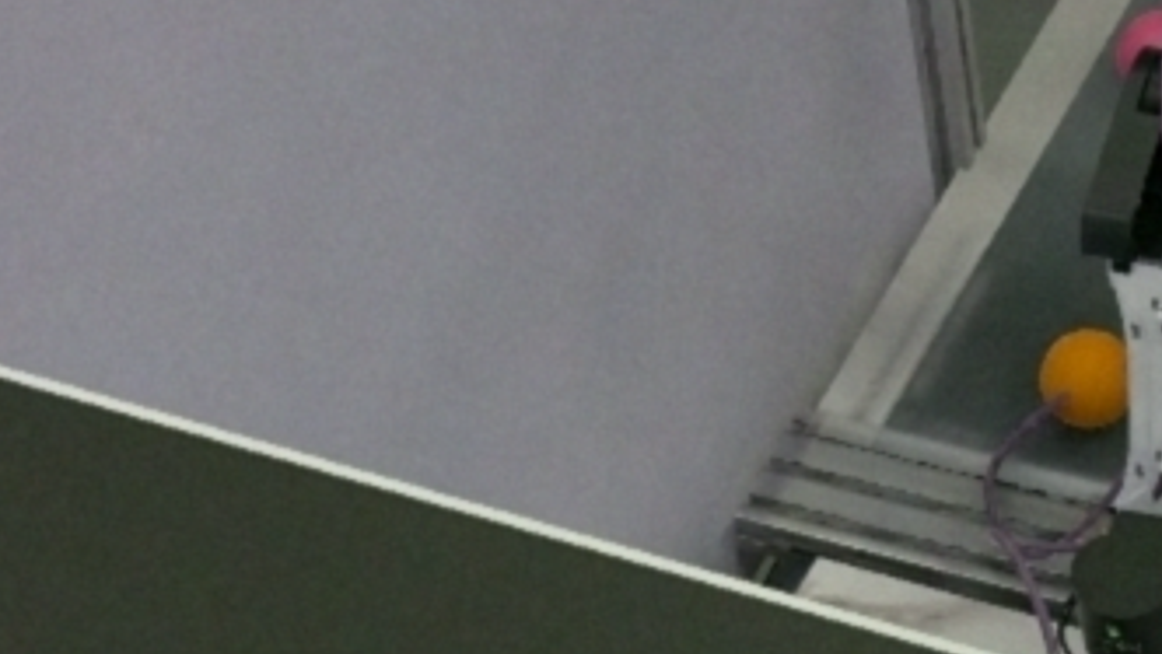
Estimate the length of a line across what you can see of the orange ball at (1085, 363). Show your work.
Real span ≈ 5.5 cm
Opposite edges: (1085, 329), (1085, 426)
Span in pixels = 426 − 329 = 97 px
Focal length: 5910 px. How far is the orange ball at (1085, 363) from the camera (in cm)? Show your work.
Distance from the camera = focal length × real span / span in pixels = 5910 × 5.5 / 97 = 335.1 cm
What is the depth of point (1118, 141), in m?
2.962
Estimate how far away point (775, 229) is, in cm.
333.0
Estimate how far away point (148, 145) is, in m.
2.617
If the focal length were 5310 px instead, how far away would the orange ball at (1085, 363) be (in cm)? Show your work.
Distance from the camera = focal length × real span / span in pixels = 5310 × 5.5 / 97 = 301.1 cm
